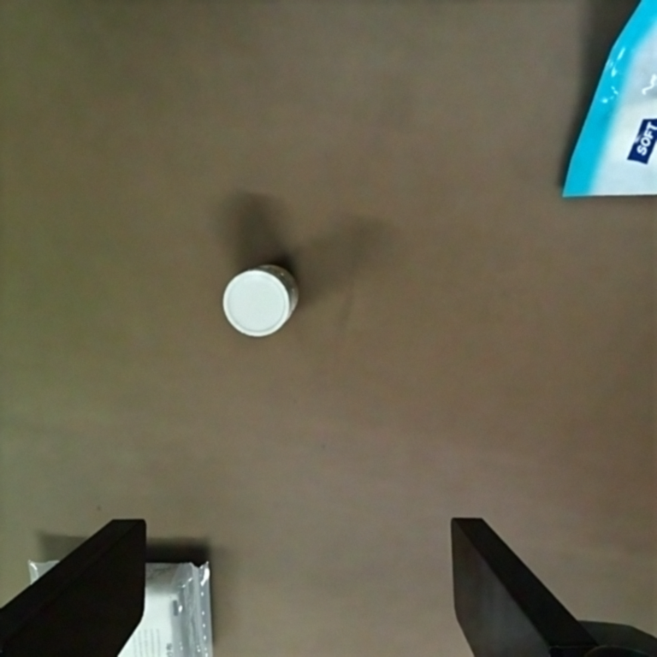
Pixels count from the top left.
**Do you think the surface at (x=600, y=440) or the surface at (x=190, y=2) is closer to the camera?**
The surface at (x=190, y=2)

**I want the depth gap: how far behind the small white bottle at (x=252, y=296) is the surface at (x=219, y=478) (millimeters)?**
73 millimetres

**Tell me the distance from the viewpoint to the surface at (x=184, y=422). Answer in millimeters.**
255 millimetres

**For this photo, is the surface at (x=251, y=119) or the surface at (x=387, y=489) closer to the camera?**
The surface at (x=251, y=119)

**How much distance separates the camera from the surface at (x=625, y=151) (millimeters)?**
206 millimetres

